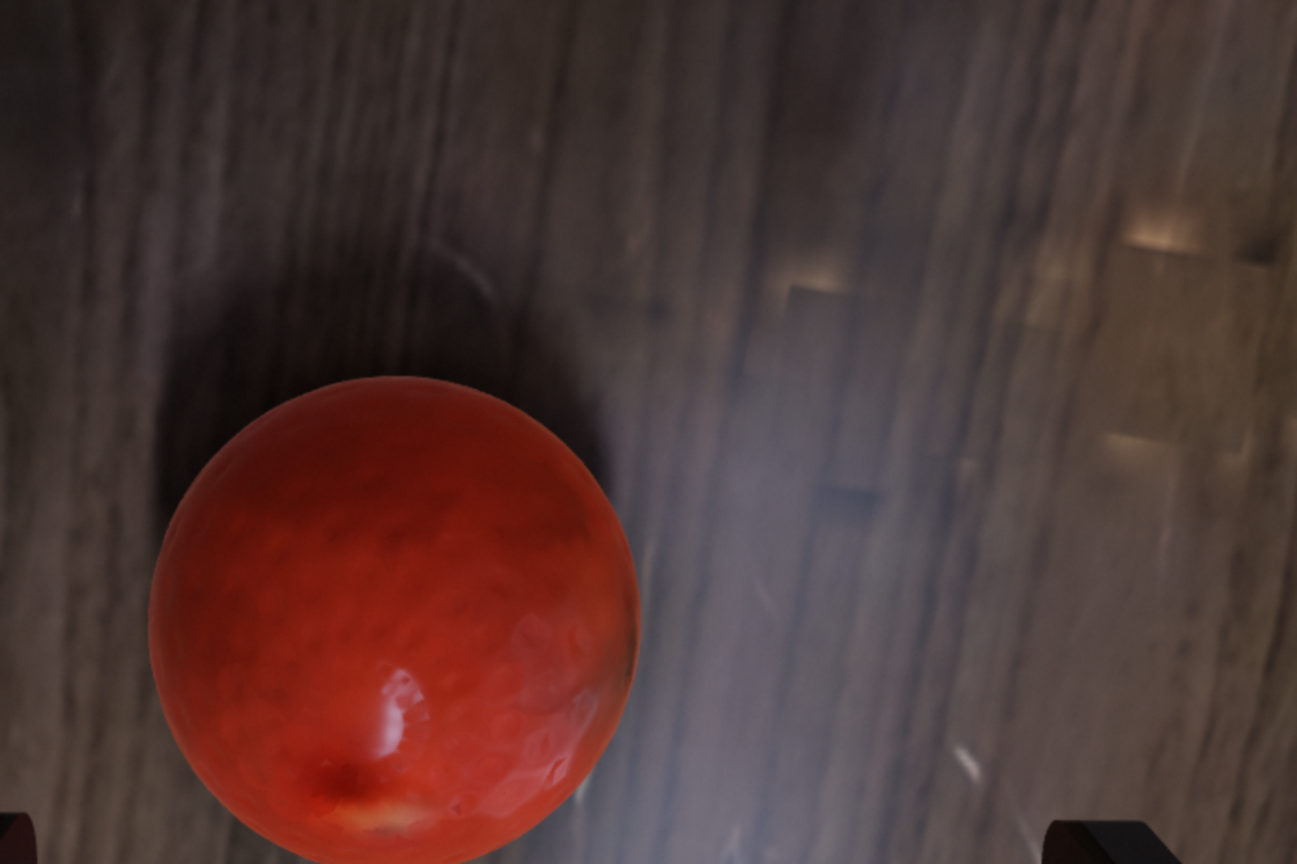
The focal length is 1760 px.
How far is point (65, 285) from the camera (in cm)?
23.3
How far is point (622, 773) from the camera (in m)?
0.246
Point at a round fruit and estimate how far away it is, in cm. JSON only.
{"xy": [407, 706], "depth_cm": 18.1}
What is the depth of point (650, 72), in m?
0.227
